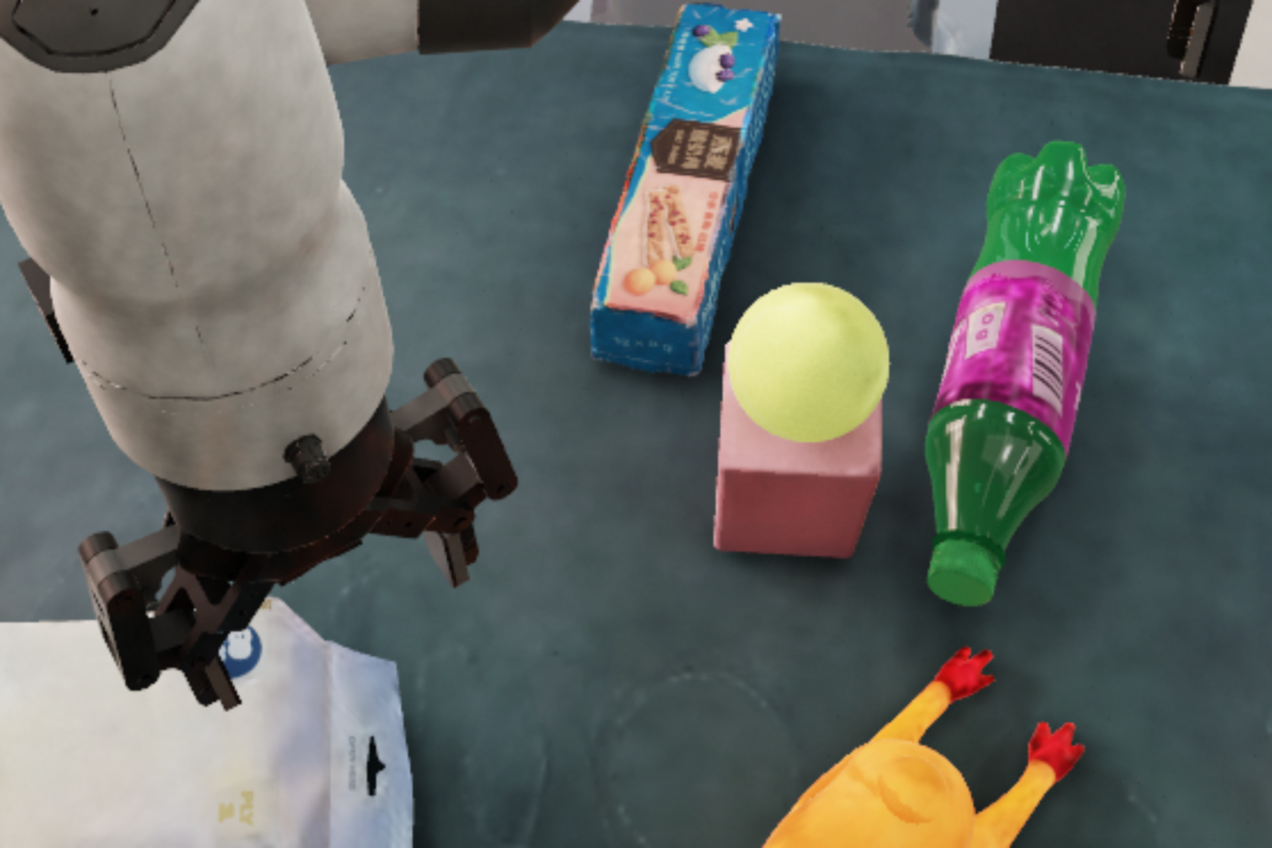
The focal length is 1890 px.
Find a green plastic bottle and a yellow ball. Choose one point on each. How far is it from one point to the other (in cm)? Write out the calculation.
Green plastic bottle: pixel (997, 329), depth ≈ 84.8 cm
Yellow ball: pixel (794, 363), depth ≈ 76.3 cm
Gap in the image plane ≈ 10.3 cm
Depth gap = 84.8 − 76.3 = 8.5 cm
Straight-line distance = √(gap in the image plane² + depth gap²) = √(10.3² + 8.5²) = 13.4 cm
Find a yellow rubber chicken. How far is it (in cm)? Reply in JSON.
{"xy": [908, 787], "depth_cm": 69.8}
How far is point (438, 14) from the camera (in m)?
0.514
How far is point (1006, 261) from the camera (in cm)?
87.5
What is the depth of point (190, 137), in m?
0.427
